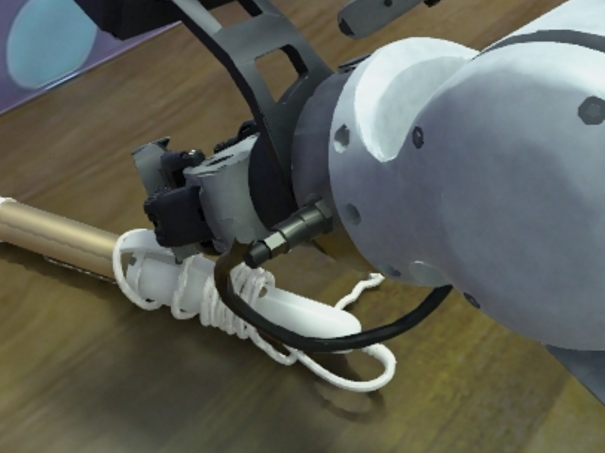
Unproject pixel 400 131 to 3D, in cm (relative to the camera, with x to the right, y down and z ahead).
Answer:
(3.0, -2.9, 22.2)

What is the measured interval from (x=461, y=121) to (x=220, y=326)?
0.26 metres

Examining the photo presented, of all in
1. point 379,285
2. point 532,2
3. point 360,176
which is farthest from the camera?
point 532,2

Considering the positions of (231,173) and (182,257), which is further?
(182,257)

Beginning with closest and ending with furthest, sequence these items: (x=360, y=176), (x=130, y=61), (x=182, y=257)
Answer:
(x=360, y=176) → (x=182, y=257) → (x=130, y=61)

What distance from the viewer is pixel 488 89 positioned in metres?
0.15

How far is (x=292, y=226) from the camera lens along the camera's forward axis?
0.22 meters

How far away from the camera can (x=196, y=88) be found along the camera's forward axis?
1.897 ft

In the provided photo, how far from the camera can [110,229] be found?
1.511 feet

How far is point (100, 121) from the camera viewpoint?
1.756 feet

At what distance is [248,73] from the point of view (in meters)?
0.24

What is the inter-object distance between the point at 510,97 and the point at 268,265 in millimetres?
319

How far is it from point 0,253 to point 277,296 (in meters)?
0.18

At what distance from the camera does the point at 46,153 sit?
503 millimetres

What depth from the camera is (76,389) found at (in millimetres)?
378

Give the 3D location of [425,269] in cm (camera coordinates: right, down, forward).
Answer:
(3.8, 1.3, 22.6)

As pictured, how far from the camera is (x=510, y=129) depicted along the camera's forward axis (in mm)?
149

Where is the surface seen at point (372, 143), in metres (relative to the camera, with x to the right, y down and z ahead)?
(0.020, -0.024, 0.205)

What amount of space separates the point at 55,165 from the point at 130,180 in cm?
5.5

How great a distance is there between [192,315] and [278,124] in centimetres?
19.8

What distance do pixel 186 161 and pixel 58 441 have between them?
166 mm

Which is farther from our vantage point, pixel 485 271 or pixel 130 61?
pixel 130 61

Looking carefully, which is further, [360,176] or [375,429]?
[375,429]
